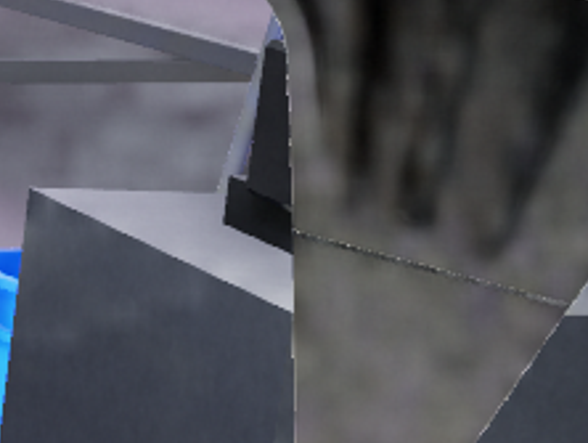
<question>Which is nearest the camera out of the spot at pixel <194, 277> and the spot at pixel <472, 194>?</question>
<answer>Closer: the spot at pixel <472, 194></answer>
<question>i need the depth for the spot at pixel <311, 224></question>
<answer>336 mm, roughly.</answer>
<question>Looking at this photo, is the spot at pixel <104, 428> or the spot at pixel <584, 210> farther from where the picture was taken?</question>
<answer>The spot at pixel <104, 428> sits farther back.</answer>
